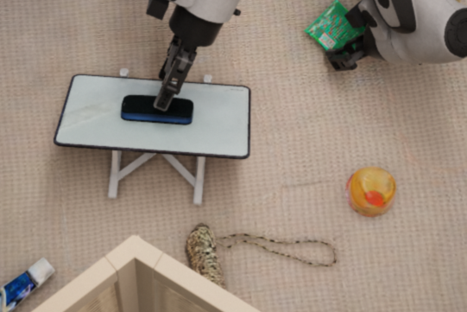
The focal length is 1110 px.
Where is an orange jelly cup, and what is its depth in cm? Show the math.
Pixel: (369, 186)
Opposite edges: (345, 191), (396, 191)
Size in pixels = 396 − 345 = 51 px
True size ≈ 8.5 cm
Distance from the camera = focal length × true size ÷ size in pixels = 1110 × 8.5 ÷ 51 = 185.0 cm
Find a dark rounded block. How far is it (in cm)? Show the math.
Pixel: (144, 111)
Opposite edges: (121, 106), (193, 112)
Size in pixels = √((193 − 121)² + (112 − 106)²) = 72 px
True size ≈ 11.3 cm
Distance from the camera = focal length × true size ÷ size in pixels = 1110 × 11.3 ÷ 72 = 174.2 cm
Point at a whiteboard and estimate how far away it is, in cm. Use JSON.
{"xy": [222, 111], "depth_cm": 177.2}
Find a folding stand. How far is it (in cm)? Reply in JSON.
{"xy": [113, 191], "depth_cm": 181.2}
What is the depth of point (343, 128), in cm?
186.6
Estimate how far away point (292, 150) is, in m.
1.851
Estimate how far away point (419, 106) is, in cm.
188.0
